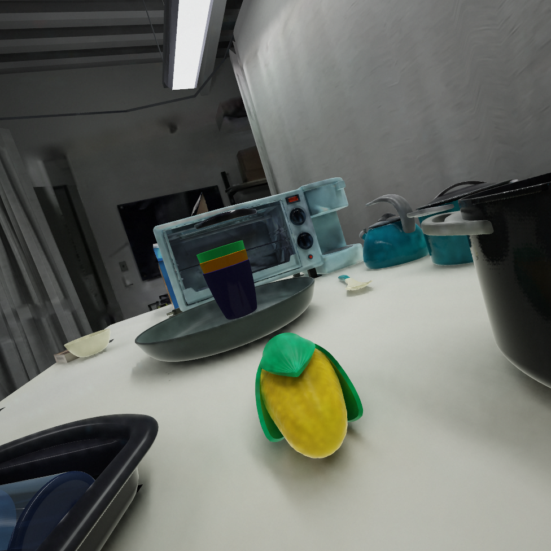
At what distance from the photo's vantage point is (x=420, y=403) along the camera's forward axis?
0.142 meters

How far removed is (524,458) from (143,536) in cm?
14.4

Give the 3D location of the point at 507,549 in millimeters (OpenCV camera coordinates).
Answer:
(61, 72, 76)

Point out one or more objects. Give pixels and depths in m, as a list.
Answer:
- gray round plate (291,301): 0.316 m
- toy corn (327,398): 0.119 m
- cream bowl (97,342): 0.561 m
- green cup (203,259): 0.439 m
- teal kettle (403,245): 0.497 m

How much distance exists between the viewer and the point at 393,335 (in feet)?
0.747

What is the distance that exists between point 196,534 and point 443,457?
0.097m

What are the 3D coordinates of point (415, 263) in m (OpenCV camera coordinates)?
(0.231, -0.020, 0.478)

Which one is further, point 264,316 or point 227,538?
point 264,316

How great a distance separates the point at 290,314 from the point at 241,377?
103mm

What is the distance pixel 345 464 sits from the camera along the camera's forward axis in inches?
4.70

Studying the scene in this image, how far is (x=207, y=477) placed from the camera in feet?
0.448

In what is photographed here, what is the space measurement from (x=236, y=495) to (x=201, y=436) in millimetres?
58

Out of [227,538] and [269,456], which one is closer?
[227,538]

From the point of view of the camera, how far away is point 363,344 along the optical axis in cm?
23.0

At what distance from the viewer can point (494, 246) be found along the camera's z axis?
115mm

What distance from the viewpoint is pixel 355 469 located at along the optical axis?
115 mm

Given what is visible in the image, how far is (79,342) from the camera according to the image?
1.781 feet

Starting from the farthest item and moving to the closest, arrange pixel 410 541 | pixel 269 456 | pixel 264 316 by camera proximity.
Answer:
pixel 264 316 → pixel 269 456 → pixel 410 541
